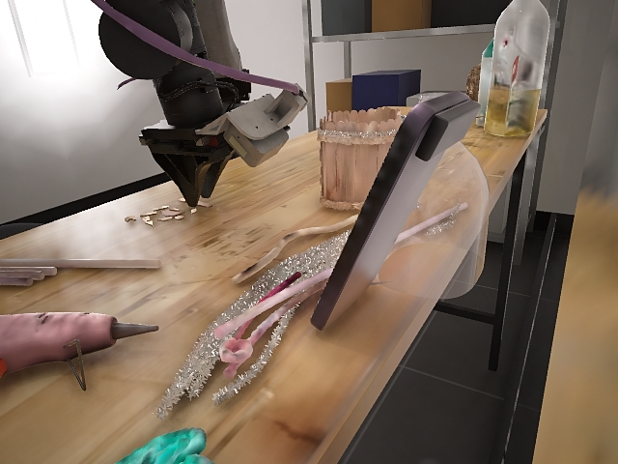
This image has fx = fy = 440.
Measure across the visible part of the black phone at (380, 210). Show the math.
Physical size ≈ 14.9 cm
Edge pixels: (310, 322), (457, 90)
Size in the image = sqrt((457 - 310)^2 + (322 - 90)^2) = 275 px
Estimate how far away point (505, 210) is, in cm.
192.0
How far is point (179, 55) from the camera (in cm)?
28.6
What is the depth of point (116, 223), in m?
0.473
